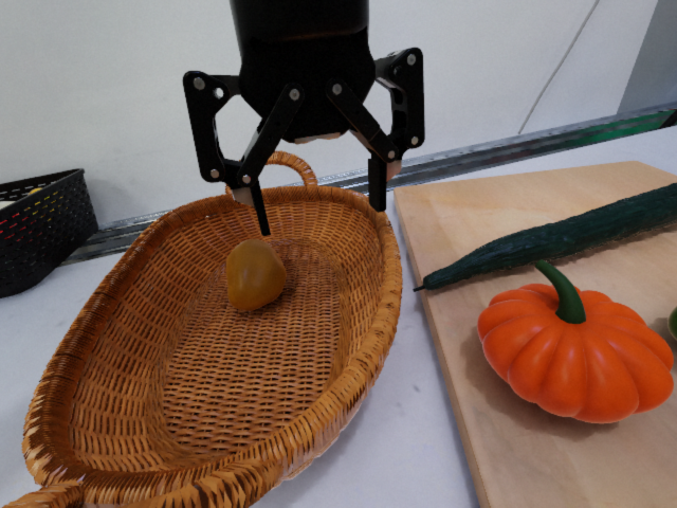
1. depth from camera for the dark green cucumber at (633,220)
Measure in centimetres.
Maybe 28.2 centimeters.
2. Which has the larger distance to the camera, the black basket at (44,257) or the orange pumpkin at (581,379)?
It's the black basket.
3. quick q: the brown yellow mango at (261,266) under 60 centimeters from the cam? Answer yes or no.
yes
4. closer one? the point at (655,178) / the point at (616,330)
The point at (616,330) is nearer the lens.
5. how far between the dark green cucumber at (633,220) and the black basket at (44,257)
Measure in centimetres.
My estimate is 75.6 centimeters.
